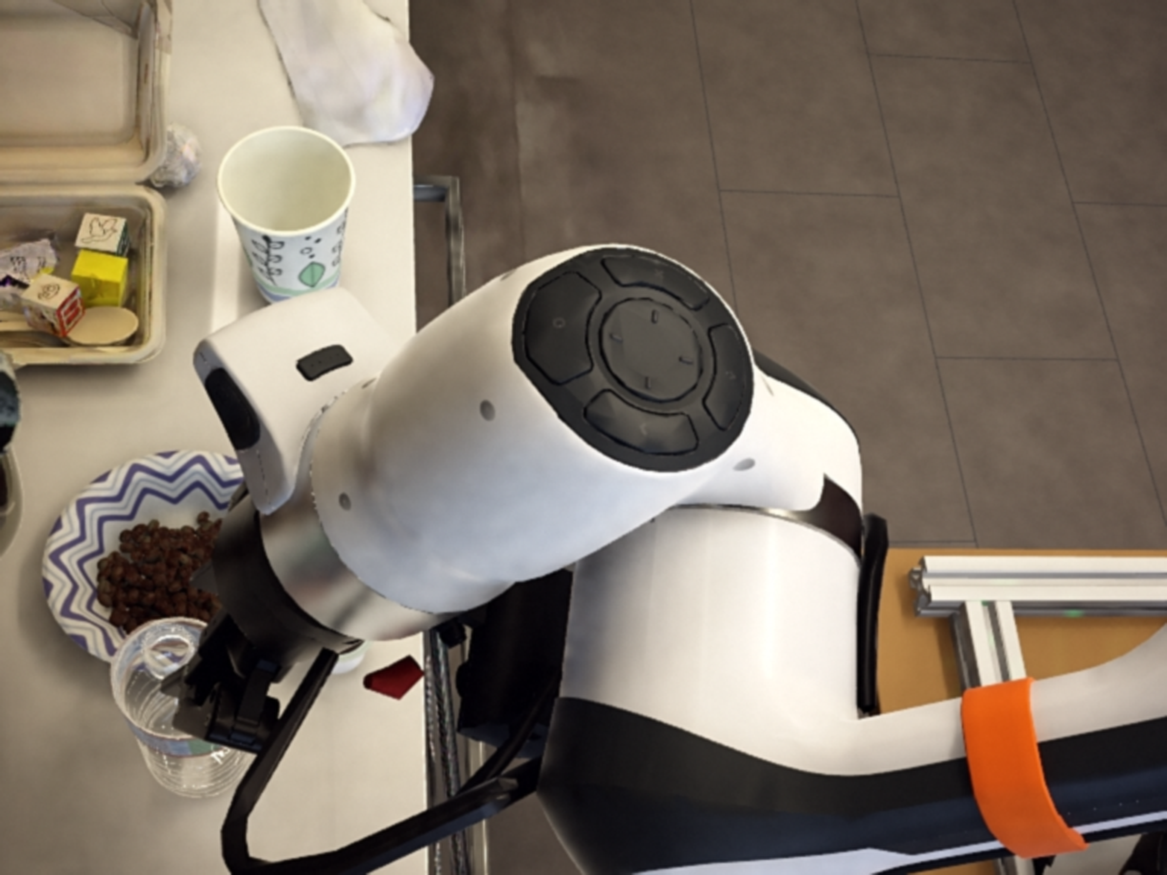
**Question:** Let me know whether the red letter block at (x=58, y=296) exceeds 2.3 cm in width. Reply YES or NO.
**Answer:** YES

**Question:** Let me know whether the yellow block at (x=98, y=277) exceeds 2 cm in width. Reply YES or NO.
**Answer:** YES

